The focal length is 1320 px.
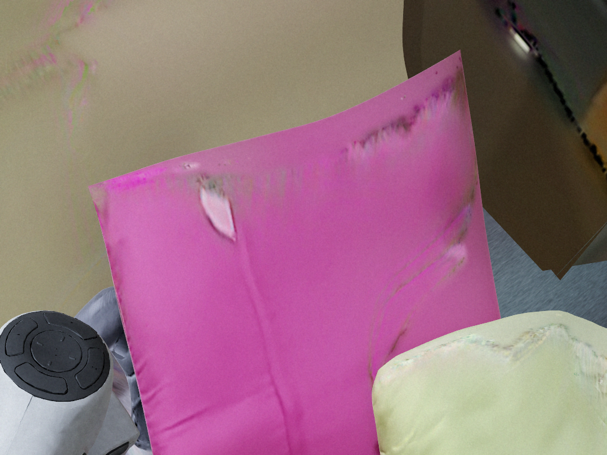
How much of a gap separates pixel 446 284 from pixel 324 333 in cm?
13.8

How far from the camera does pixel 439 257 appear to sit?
126.0 centimetres

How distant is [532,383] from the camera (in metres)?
1.226

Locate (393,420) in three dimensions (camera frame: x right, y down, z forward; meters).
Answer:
(0.080, 0.172, 1.179)

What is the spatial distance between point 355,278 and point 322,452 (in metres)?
0.162

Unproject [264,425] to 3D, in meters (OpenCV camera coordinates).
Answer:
(-0.035, 0.177, 1.180)

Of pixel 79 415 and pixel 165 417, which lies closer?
pixel 79 415

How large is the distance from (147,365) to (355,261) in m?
0.212

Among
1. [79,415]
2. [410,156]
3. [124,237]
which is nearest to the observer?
[79,415]

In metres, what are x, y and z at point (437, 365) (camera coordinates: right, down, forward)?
(0.120, 0.125, 1.191)

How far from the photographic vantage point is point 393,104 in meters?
1.282

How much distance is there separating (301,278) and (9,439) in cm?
46.4

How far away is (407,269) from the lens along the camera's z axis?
4.077 ft

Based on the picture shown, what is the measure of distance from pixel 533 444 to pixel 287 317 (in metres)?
0.254

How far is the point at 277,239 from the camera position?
1184 millimetres

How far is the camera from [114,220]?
116.6 centimetres

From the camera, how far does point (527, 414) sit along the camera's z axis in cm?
121.4

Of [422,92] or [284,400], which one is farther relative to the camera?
[422,92]

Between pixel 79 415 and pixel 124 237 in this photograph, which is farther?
pixel 124 237

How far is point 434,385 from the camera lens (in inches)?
46.68

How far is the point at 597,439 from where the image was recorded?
125.7 cm

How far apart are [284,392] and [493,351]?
0.648 ft

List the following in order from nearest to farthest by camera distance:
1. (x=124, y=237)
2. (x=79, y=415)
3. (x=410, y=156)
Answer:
(x=79, y=415) → (x=124, y=237) → (x=410, y=156)
